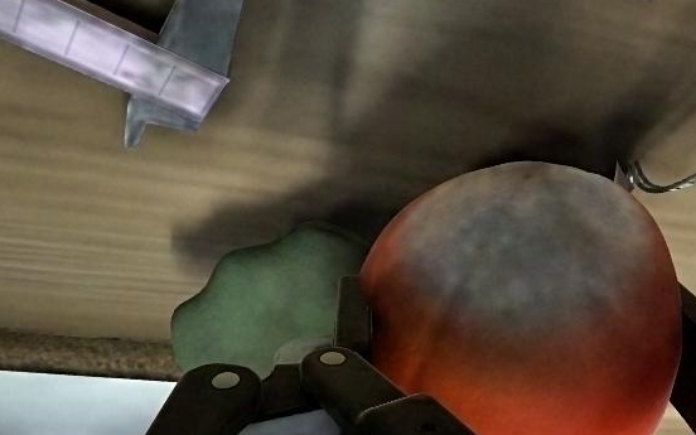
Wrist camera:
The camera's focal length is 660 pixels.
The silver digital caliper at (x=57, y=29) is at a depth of 133 millimetres.
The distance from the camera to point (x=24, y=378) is 243 millimetres.
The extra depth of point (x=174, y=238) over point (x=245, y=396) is 94 millimetres.
